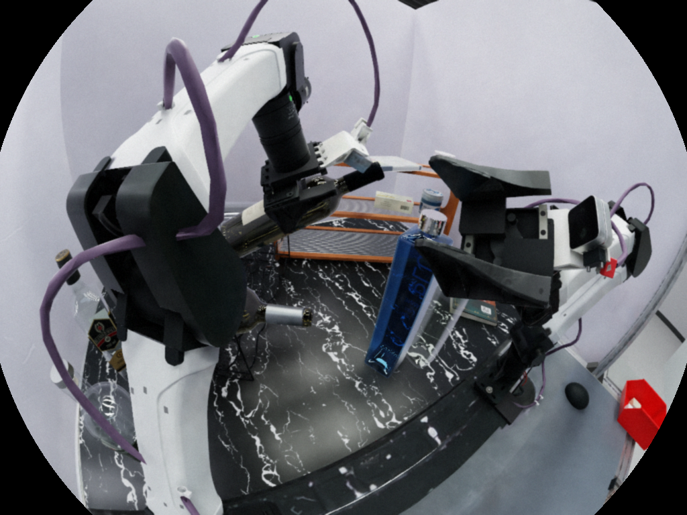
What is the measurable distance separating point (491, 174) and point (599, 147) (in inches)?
19.99

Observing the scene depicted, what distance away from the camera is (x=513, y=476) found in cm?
23.5

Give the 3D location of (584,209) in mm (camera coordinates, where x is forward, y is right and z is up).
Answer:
(140, 211, 42)

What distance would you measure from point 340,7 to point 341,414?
3.520 ft

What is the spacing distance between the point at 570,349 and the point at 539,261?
2.089ft

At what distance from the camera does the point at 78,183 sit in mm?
77

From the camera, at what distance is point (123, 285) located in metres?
0.11

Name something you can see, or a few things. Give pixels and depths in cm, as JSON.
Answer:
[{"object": "pale box", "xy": [388, 202], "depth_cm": 67.8}]

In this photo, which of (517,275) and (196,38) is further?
(196,38)

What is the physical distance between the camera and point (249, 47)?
6.16 inches

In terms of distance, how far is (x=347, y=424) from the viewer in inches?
13.51

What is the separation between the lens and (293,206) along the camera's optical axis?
0.34m

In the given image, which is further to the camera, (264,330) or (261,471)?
(264,330)

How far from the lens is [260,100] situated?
0.18 meters

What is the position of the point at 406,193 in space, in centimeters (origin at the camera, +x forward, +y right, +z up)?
(99.0, 26.5, 26.8)

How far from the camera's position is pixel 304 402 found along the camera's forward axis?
0.37 meters

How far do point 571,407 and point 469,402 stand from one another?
302mm
